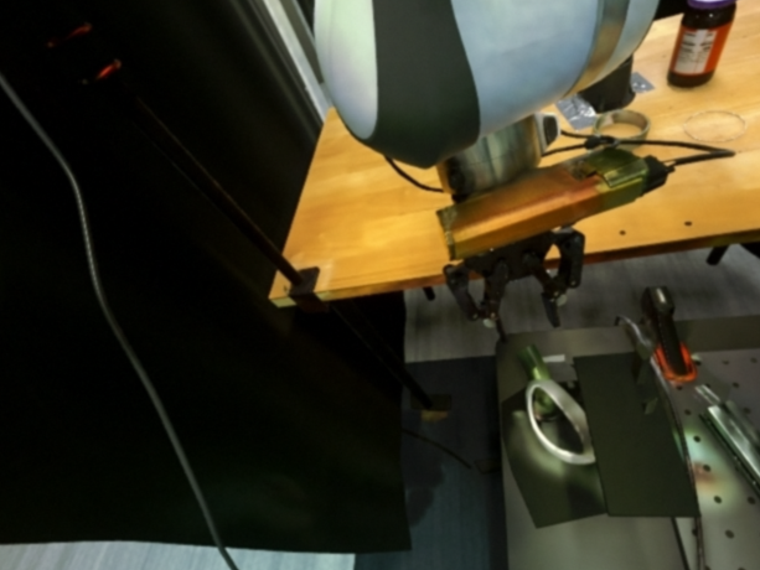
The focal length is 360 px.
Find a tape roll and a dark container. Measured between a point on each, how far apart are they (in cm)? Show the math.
Tape roll: at (627, 115), depth ~ 61.0 cm
Dark container: at (686, 60), depth ~ 59.8 cm
Gap across the image ~ 12.5 cm
Depth gap = 61.0 - 59.8 = 1.2 cm
Total distance = sqrt(gap across the image**2 + depth gap**2) = sqrt(12.5**2 + 1.2**2) = 12.6 cm
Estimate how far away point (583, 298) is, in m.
1.40
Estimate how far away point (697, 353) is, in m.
0.40
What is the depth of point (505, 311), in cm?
145.1
